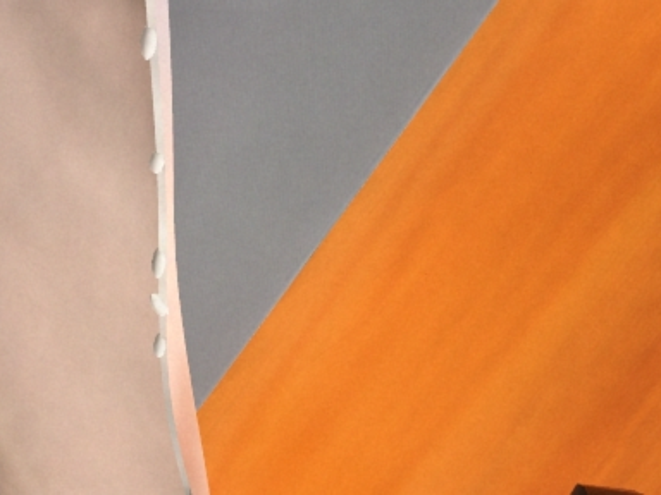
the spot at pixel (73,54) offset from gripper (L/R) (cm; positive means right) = -2.0
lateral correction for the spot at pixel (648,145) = right
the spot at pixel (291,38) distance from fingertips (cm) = 12.8
